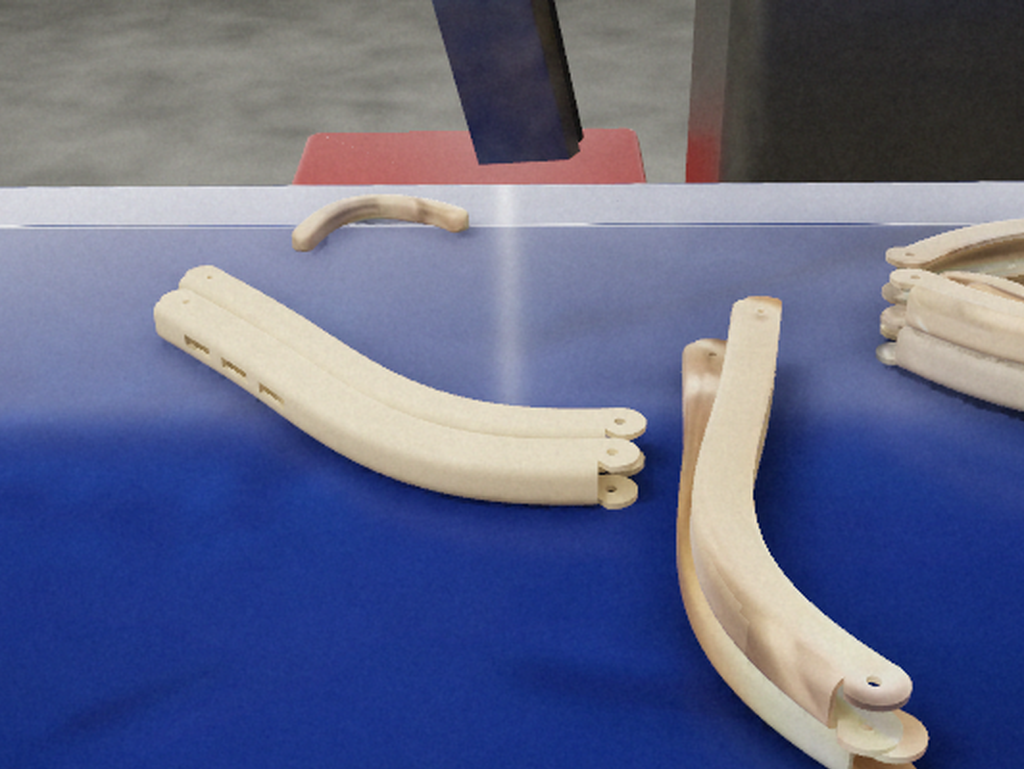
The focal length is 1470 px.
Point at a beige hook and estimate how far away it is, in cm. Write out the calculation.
Position in the image: (352, 212)
Edges: (295, 228), (456, 207)
Span in the image = √((456 − 295)² + (228 − 207)²) = 162 px
Physical span ≈ 4.3 cm
Depth = focal length × physical span ÷ span in the image = 1470 × 4.3 ÷ 162 = 39.0 cm
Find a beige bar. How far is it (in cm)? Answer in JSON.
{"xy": [732, 550], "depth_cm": 23.7}
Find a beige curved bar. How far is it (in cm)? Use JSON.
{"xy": [239, 297], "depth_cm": 34.3}
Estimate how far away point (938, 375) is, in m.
0.31
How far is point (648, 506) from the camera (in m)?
0.28
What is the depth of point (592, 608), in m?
0.26
